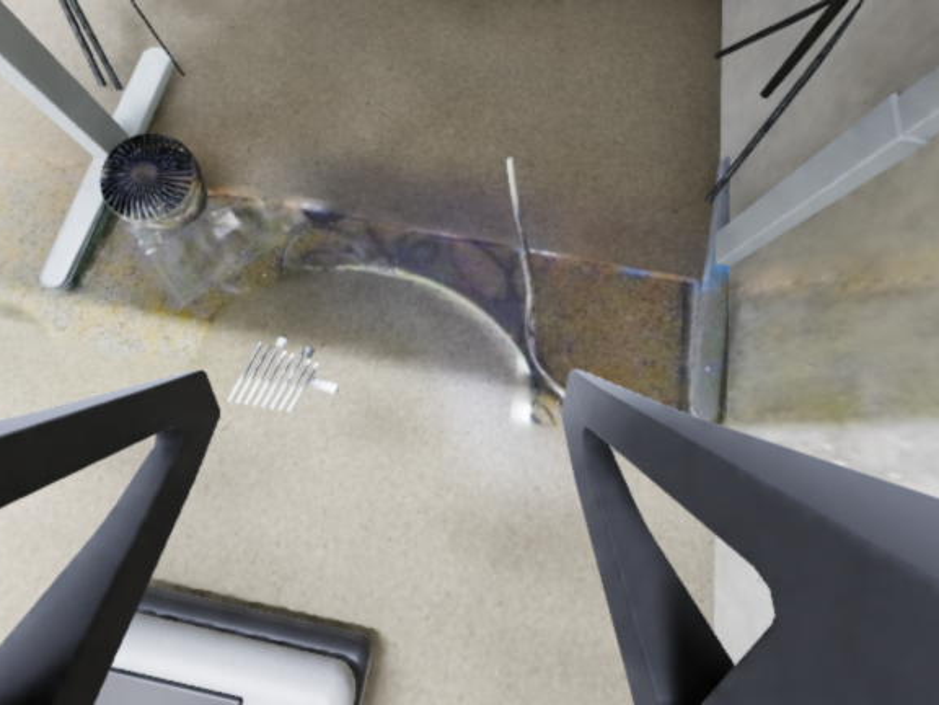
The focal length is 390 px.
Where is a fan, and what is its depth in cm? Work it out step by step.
Position in the image: (175, 198)
Edge pixels: (141, 226), (170, 137)
Apparent size = √((170 − 141)² + (226 − 137)²) = 94 px
Actual size ≈ 21.1 cm
Distance from the camera = focal length × actual size ÷ apparent size = 390 × 21.1 ÷ 94 = 87.5 cm
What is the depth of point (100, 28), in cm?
104.0
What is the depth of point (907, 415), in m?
0.481
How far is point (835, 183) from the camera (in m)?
0.606
